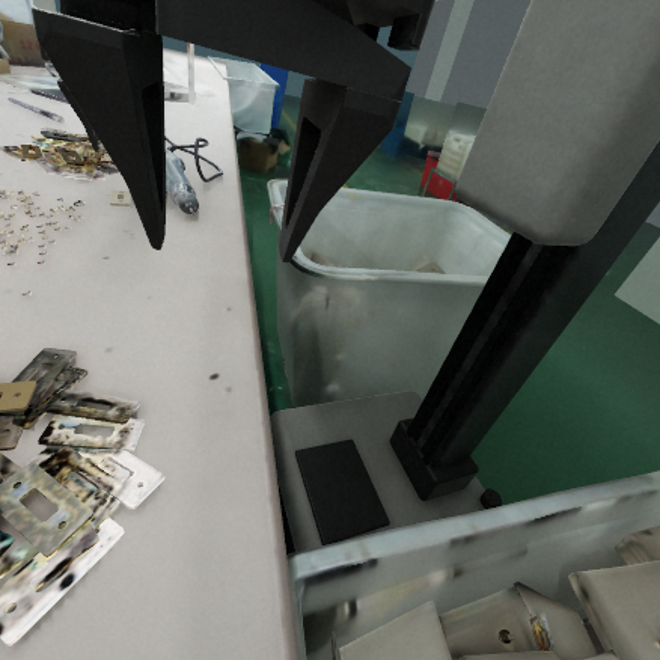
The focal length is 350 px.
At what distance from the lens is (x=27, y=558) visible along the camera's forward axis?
0.500ft

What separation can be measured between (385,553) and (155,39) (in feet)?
1.615

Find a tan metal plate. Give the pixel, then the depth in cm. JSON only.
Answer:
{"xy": [26, 391], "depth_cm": 20.3}

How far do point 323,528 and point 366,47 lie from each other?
2.512 ft

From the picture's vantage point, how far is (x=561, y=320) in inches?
21.89

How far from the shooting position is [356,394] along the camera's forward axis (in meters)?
1.151

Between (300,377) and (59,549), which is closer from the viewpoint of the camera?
(59,549)

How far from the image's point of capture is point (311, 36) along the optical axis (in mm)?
89

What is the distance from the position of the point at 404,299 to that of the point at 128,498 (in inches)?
31.22

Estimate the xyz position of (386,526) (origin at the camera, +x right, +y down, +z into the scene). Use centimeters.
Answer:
(11.6, 39.0, 74.4)

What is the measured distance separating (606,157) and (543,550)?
0.555 m

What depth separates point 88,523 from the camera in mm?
164

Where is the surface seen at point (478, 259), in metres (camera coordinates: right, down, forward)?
(0.576, -0.284, 1.334)

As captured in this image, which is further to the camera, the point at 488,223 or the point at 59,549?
the point at 488,223

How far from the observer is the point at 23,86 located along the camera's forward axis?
825 millimetres

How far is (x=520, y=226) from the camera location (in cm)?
38.9

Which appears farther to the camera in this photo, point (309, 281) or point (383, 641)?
point (309, 281)

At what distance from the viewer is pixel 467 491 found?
845mm
